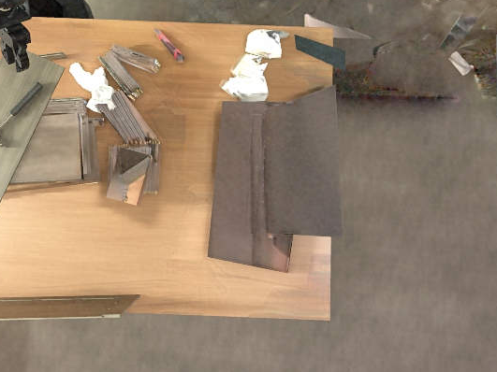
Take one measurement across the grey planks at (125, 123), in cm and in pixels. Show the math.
True span ~ 12.0 cm
Edge pixels: (116, 130), (139, 113)
Span in the image = sqrt((139 - 116)**2 + (130 - 113)**2) = 29 px
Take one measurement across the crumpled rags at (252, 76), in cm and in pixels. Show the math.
True span ~ 16.8 cm
Edge pixels: (238, 96), (263, 63)
Span in the image = sqrt((263 - 238)**2 + (96 - 63)**2) = 41 px
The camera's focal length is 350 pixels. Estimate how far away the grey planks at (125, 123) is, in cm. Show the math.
Depth = focal length * true span / span in the image = 350 * 12.0 / 29 = 144.8 cm
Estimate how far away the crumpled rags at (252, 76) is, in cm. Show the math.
Depth = focal length * true span / span in the image = 350 * 16.8 / 41 = 143.4 cm
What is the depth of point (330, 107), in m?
1.455
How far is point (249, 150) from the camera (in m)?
1.467
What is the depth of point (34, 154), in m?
1.255
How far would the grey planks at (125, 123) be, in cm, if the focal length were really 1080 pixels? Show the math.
Depth = focal length * true span / span in the image = 1080 * 12.0 / 29 = 446.9 cm
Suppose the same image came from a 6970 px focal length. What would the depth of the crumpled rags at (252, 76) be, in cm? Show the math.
Depth = focal length * true span / span in the image = 6970 * 16.8 / 41 = 2856.0 cm
